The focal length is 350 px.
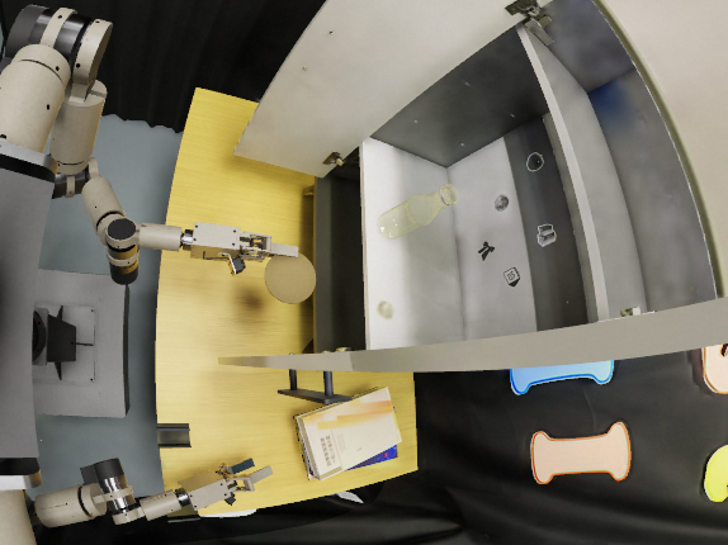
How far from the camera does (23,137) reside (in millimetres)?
265

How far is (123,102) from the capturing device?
1.258 m

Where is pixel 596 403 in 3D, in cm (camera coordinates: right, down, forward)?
(57.4, 32.2, 69.9)

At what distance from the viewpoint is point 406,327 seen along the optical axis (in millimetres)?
705

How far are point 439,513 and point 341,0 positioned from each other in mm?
1374

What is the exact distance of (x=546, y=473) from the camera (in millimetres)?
763

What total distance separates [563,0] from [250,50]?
3.719ft

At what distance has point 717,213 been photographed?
0.648 feet

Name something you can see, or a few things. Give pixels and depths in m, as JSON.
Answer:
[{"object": "book", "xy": [358, 430], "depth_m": 0.810}, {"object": "round brown coaster", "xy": [284, 284], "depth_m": 0.629}, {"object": "cabinet", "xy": [707, 155], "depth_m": 0.203}, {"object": "clear bottle", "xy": [400, 226], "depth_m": 0.673}]

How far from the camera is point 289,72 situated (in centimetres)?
53.7

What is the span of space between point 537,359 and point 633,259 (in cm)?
48.4

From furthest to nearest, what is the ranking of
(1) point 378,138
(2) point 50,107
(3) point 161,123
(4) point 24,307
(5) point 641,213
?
1. (3) point 161,123
2. (1) point 378,138
3. (5) point 641,213
4. (2) point 50,107
5. (4) point 24,307

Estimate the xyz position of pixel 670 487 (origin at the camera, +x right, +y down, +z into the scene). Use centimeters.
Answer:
(75.1, 52.4, 51.6)

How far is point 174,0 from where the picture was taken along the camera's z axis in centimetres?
83.1

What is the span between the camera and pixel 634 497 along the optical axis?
0.590 m

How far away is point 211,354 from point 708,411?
3.970 feet

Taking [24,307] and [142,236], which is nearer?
[24,307]

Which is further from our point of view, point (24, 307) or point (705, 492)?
point (705, 492)
